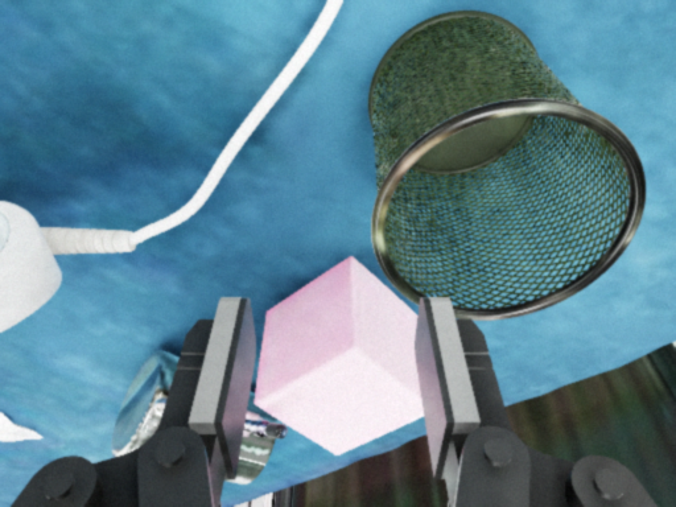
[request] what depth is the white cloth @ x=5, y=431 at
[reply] 42.0 centimeters
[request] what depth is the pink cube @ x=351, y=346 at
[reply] 26.6 centimeters
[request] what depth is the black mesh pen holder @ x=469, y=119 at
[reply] 15.5 centimeters
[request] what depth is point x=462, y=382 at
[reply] 11.5 centimeters
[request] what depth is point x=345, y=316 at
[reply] 28.5 centimeters
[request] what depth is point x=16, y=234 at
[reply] 23.5 centimeters
